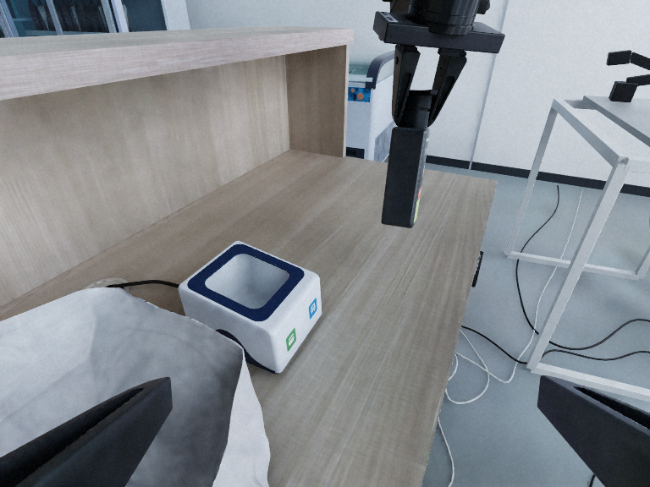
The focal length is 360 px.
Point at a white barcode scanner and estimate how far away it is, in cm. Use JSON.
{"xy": [258, 320], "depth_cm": 32.3}
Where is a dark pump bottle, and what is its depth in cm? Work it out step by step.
Position in the image: (400, 151)
Opposite edges: (397, 226), (411, 127)
Span in pixels = √((411 - 397)² + (226 - 127)²) = 100 px
True span ≈ 10.0 cm
Depth = focal length × true span / span in pixels = 360 × 10.0 / 100 = 36.0 cm
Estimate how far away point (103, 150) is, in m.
0.49
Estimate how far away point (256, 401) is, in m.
0.27
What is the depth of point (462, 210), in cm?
63.2
